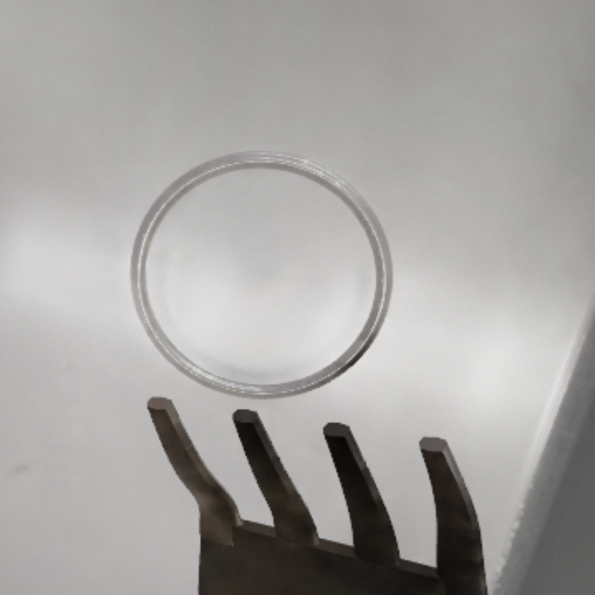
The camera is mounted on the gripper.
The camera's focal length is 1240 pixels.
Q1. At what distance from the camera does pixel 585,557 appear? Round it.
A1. 0.22 m

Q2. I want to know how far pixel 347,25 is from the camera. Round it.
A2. 0.21 m

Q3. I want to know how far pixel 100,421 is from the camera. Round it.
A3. 0.24 m

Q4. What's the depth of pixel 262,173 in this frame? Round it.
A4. 0.22 m

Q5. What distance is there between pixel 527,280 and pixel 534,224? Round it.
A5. 0.01 m

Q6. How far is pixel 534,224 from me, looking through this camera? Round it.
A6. 0.23 m

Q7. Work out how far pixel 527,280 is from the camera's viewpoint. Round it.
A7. 0.23 m

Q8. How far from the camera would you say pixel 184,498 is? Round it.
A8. 0.25 m

